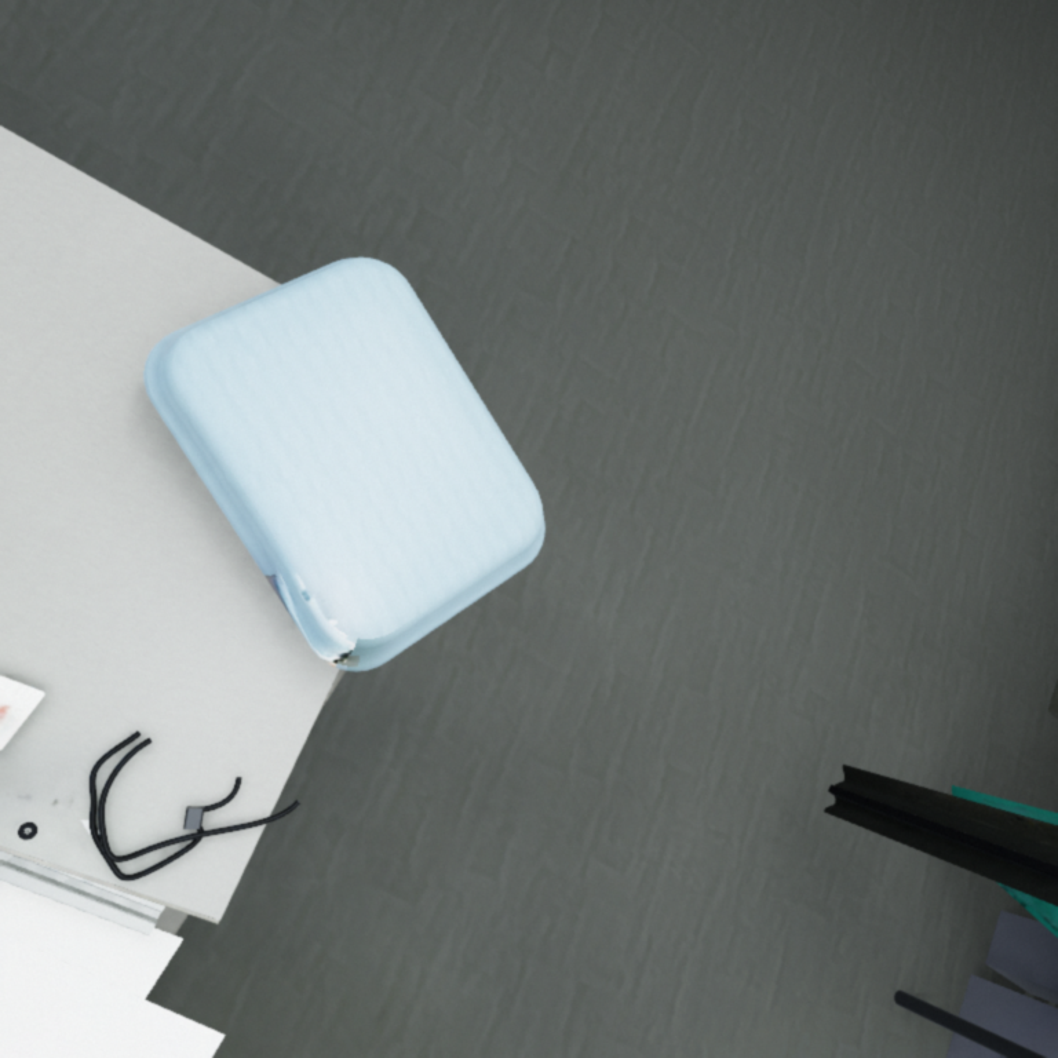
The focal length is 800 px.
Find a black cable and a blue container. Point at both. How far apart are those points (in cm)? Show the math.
Black cable: at (197, 814), depth ≈ 76.5 cm
Blue container: at (321, 433), depth ≈ 72.8 cm
Gap across the image ≈ 38.3 cm
Depth gap = 76.5 - 72.8 = 3.7 cm
Total distance = √(gap across the image² + depth gap²) = √(38.3² + 3.7²) = 38.5 cm
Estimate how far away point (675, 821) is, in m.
2.079
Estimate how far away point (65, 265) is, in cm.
81.4
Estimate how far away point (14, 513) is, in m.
0.761
